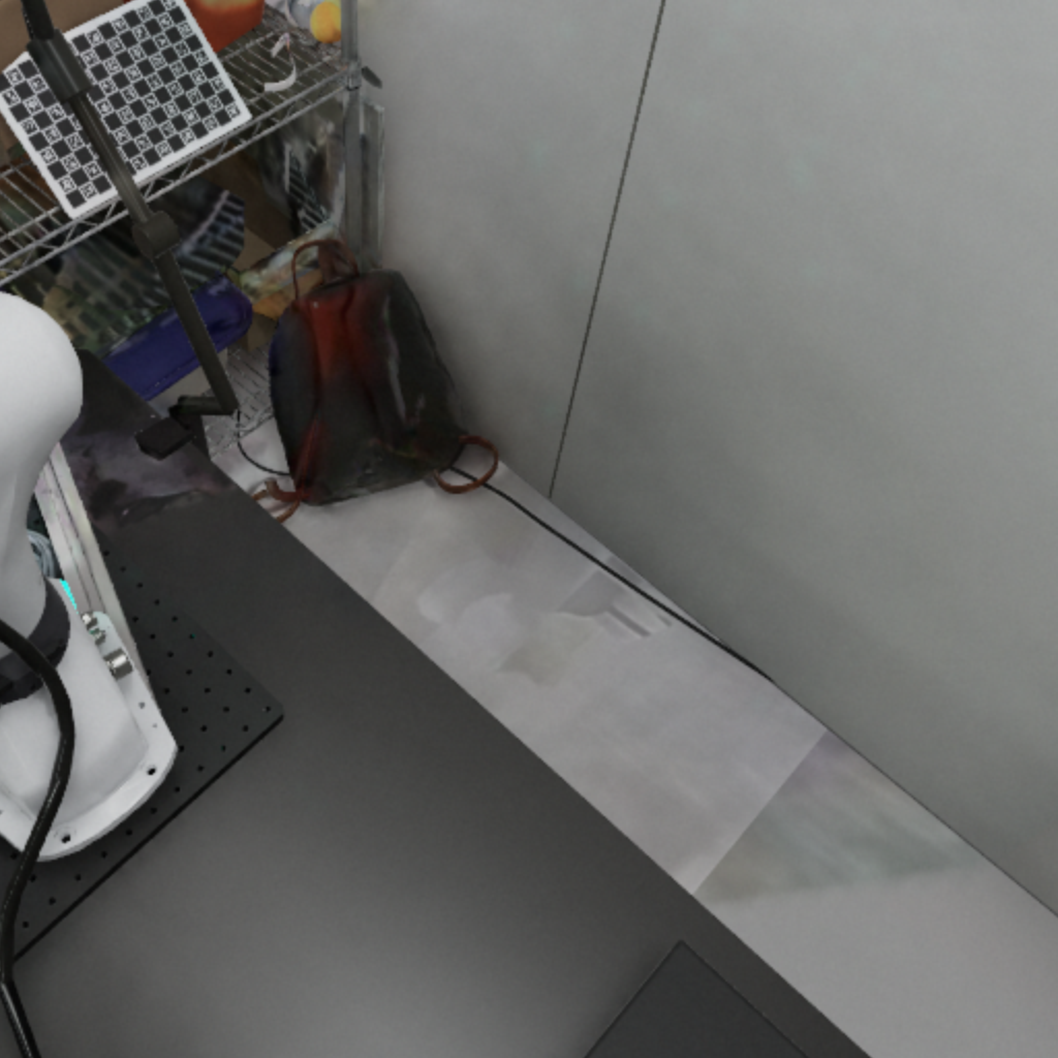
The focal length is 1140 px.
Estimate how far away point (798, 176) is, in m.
1.28
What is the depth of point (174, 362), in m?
1.80
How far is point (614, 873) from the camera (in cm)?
93.5
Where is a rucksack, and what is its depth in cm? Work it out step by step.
Position in the image: (372, 434)
Edge pixels: (337, 239), (377, 491)
Size in the image = √((377 - 337)² + (491 - 239)²) = 255 px
True size ≈ 44.7 cm
Distance = focal length · true size / size in the image = 1140 · 44.7 / 255 = 199.8 cm
